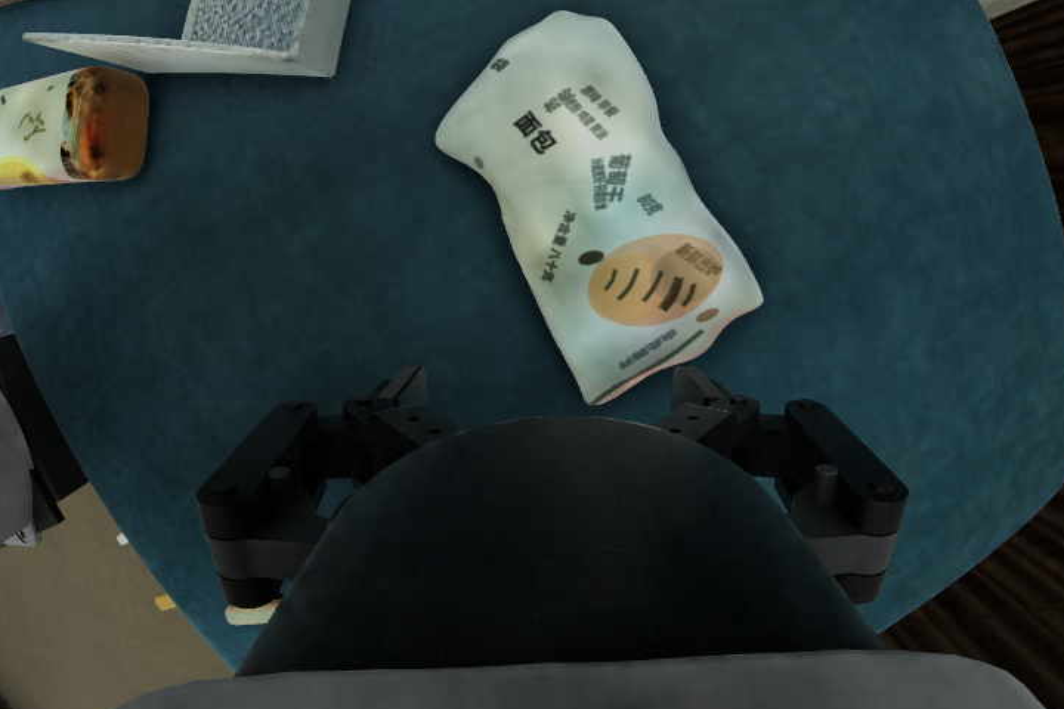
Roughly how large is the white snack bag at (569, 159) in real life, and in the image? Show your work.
Actual span ≈ 17.1 cm
Edges: (503, 44), (686, 361)
Span in the image = √((686 - 503)² + (361 - 44)²) = 366 px
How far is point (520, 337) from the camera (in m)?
0.27
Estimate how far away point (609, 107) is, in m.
0.23
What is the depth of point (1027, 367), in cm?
27.6
